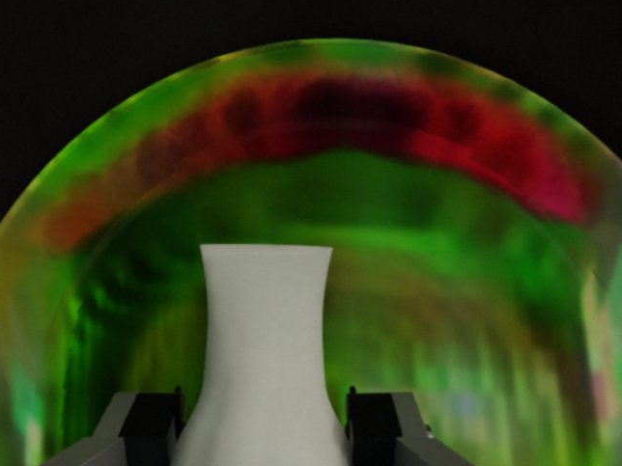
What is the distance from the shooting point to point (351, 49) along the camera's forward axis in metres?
0.133

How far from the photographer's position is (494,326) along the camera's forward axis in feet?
0.480

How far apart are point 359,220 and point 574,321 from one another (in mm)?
63

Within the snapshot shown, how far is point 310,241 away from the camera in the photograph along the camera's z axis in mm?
147

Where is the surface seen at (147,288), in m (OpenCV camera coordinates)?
(-0.043, 0.015, 0.143)

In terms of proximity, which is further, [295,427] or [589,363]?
[589,363]

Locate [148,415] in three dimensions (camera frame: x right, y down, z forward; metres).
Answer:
(-0.033, 0.037, 0.110)

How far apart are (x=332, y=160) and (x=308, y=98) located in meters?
0.018

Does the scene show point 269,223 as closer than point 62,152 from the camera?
No

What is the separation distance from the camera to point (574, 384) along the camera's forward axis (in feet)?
0.478

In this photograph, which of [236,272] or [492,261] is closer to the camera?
[236,272]

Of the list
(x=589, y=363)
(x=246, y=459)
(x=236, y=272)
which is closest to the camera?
(x=246, y=459)

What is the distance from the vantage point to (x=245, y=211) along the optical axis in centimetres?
14.7

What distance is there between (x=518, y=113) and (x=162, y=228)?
3.74 inches

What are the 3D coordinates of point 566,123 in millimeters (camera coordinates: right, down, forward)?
(61, -26, 133)

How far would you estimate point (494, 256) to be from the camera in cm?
14.8

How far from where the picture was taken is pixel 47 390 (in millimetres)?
138

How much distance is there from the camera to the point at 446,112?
0.141m

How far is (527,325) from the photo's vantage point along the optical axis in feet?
0.482

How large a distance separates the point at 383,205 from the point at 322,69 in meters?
0.039

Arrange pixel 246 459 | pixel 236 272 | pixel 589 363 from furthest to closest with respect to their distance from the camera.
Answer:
pixel 589 363
pixel 236 272
pixel 246 459

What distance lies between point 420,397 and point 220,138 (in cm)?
8.5
